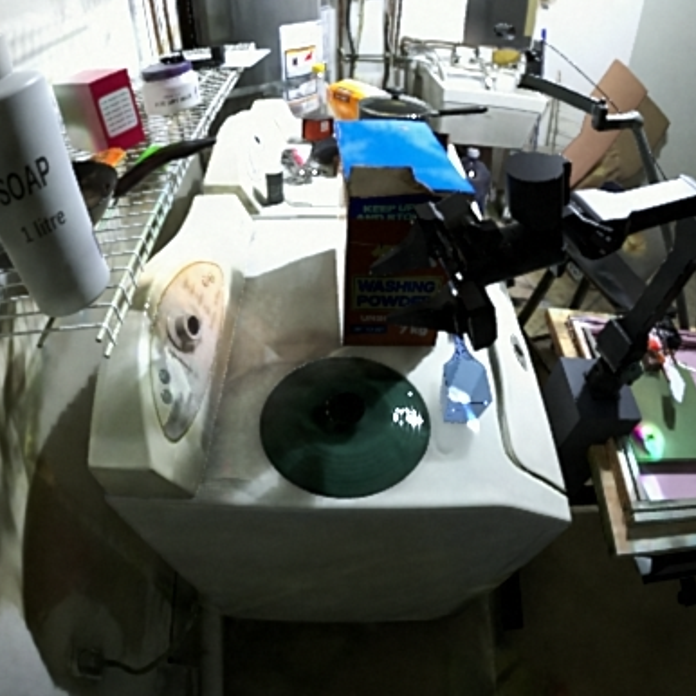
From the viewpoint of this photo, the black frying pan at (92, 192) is 51cm away.
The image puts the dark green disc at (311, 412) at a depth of 65cm.
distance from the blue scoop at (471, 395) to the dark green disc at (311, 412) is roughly 25cm
